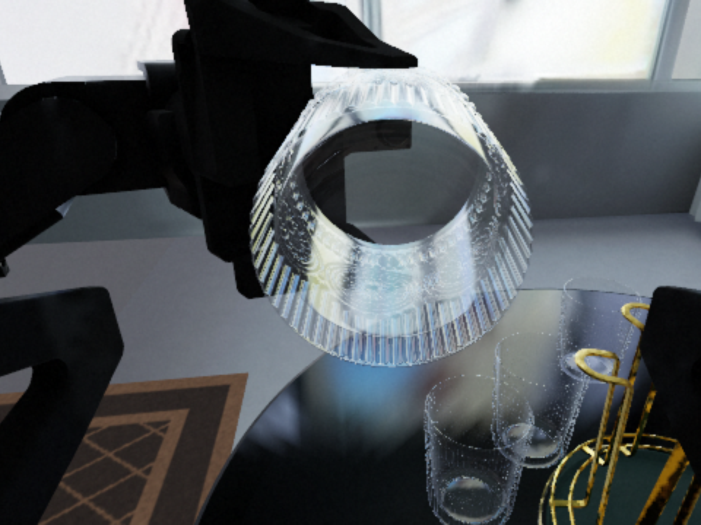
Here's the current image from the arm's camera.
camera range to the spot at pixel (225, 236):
23.4 centimeters
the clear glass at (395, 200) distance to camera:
10.3 centimeters
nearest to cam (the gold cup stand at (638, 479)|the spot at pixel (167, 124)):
The spot at pixel (167, 124)
